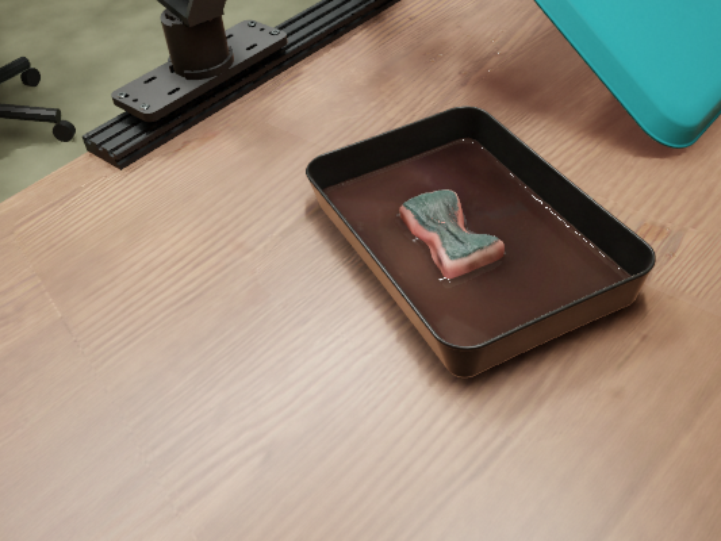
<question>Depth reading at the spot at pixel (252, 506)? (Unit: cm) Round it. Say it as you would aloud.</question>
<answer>Fifty-four centimetres.</answer>
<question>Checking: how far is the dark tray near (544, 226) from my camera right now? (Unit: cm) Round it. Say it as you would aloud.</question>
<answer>Seventy-one centimetres.</answer>
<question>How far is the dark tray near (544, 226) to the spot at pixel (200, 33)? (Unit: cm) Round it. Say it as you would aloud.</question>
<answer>Forty centimetres.</answer>
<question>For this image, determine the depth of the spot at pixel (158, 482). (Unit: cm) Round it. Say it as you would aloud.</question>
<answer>Fifty-six centimetres.</answer>
